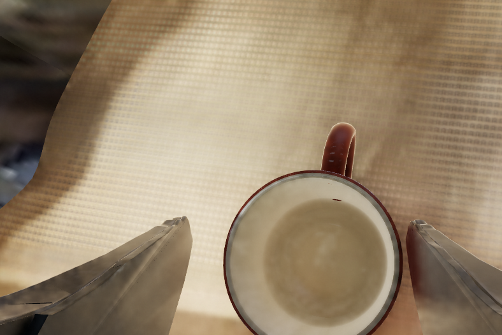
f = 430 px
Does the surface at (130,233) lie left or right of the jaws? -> left
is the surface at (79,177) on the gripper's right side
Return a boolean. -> false
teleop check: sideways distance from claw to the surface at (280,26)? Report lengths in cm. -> left 1.4 cm
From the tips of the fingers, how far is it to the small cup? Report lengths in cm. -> 6.3 cm
